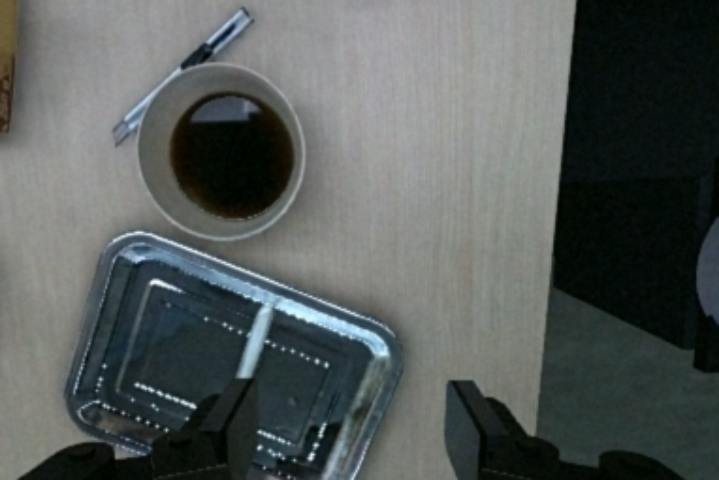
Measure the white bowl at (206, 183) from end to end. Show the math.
Real size ~ 12.1 cm
Edge pixels: (220, 62), (220, 240)
Apparent size = 240 - 62 = 178 px
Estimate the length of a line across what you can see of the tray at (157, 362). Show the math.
Real size ~ 26.4 cm
Edge pixels: (82, 318), (376, 432)
Apparent size = sqrt((376 - 82)**2 + (432 - 318)**2) = 315 px
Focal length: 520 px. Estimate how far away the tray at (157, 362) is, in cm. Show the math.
Distance from the camera = focal length * real size / apparent size = 520 * 26.4 / 315 = 43.6 cm
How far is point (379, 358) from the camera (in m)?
0.436
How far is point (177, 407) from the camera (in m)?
0.460
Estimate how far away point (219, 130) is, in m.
0.394
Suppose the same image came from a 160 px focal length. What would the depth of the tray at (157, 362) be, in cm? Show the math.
Distance from the camera = focal length * real size / apparent size = 160 * 26.4 / 315 = 13.4 cm
